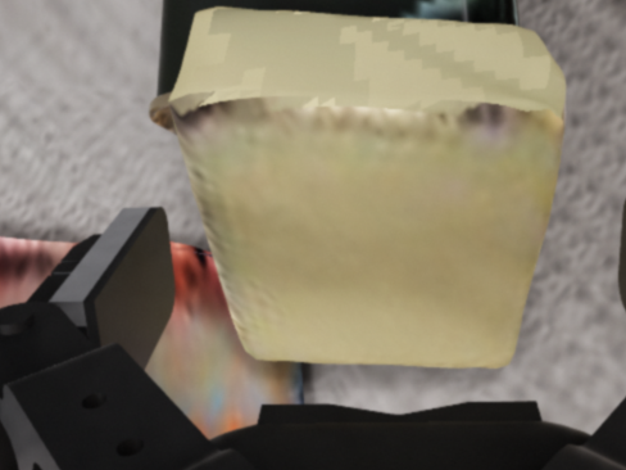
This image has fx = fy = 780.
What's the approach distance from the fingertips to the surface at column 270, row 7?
39 mm.
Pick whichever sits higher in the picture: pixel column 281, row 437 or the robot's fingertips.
The robot's fingertips.
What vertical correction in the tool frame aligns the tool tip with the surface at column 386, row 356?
Down by 42 mm.
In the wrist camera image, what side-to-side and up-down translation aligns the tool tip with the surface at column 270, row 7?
Left by 28 mm, then up by 39 mm.
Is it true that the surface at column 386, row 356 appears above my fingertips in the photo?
No.
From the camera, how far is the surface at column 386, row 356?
187 mm.
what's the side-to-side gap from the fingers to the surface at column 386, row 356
Left by 1 mm.
